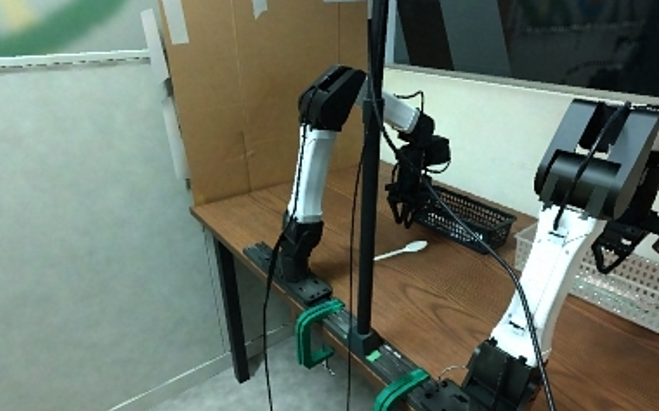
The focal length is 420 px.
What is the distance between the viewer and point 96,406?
1.40 metres

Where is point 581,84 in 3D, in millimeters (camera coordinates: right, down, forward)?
(668, -320, 1105)

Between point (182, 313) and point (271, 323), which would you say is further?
point (271, 323)

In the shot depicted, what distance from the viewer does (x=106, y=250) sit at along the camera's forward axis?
1252mm

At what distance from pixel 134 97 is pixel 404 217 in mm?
797

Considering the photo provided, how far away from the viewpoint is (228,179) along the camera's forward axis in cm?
138.3

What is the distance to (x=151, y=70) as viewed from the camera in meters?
1.17

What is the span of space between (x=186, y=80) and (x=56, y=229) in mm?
540

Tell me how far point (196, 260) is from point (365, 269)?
92.9cm

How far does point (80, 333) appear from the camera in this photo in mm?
1286

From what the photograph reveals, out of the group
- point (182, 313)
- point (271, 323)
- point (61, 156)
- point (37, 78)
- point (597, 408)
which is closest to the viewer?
point (597, 408)

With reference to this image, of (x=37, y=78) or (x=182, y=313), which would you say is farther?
(x=182, y=313)

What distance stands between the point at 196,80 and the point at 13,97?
43.3 cm

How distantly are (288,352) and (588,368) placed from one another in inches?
49.90

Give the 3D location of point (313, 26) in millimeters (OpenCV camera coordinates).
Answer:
(-52, -580, 1393)

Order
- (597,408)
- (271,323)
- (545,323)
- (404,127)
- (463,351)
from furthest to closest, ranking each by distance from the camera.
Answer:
(271,323) → (404,127) → (463,351) → (597,408) → (545,323)

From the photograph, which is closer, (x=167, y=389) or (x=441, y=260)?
(x=441, y=260)

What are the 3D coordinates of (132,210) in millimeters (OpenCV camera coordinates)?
(-584, 17, 1260)

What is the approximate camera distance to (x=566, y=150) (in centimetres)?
48.7

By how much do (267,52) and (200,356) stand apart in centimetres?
112.5

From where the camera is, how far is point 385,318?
2.805 feet

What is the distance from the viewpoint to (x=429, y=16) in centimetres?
143.8

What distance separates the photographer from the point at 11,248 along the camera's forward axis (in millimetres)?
1105
